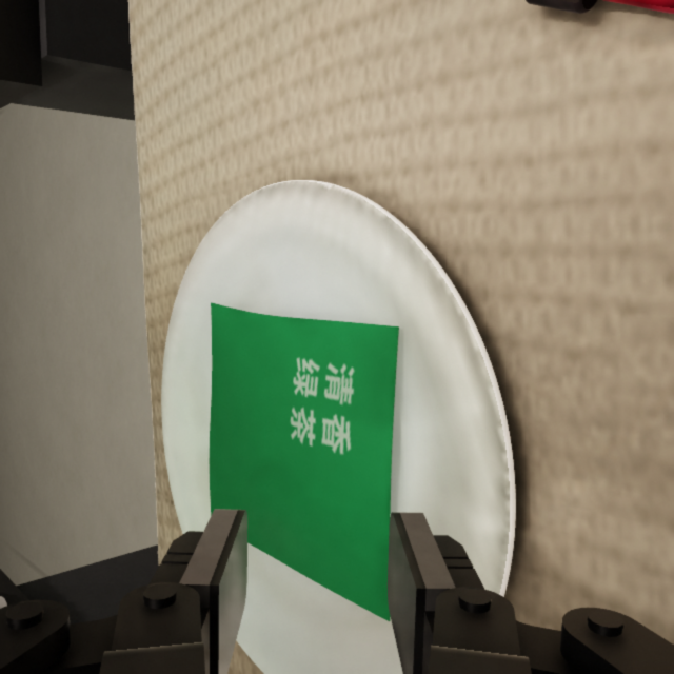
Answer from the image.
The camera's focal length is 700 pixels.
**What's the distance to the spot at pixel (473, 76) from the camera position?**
17.4 centimeters

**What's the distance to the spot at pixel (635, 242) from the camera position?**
14.6 centimeters

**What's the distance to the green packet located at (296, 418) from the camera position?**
21.9 centimeters

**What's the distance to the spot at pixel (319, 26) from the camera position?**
21.5 centimeters

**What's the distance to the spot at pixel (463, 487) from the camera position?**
17.5 centimeters

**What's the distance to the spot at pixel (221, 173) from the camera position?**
26.2 centimeters

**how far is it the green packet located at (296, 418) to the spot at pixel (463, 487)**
6.4 centimeters

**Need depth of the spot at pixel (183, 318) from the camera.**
27.4 centimeters

